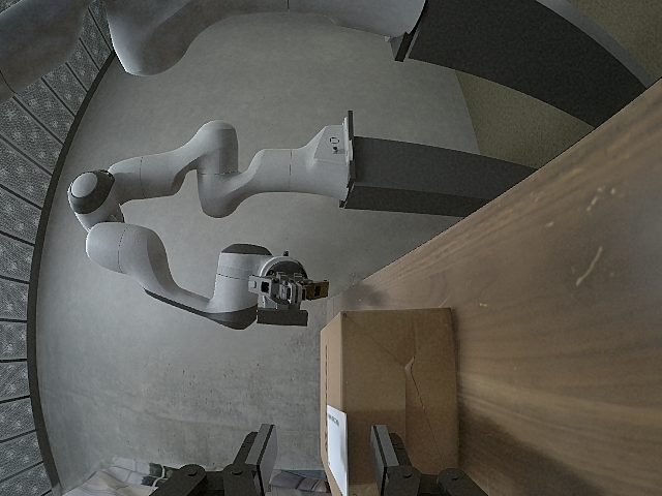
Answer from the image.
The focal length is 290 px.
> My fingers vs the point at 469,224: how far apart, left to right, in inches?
4 to the right
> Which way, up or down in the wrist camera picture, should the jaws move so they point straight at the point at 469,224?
up
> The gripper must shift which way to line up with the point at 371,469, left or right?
right
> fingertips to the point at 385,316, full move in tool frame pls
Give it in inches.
2 to the right, then 2 up, then 2 forward
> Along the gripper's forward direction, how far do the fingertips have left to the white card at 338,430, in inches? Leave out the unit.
1
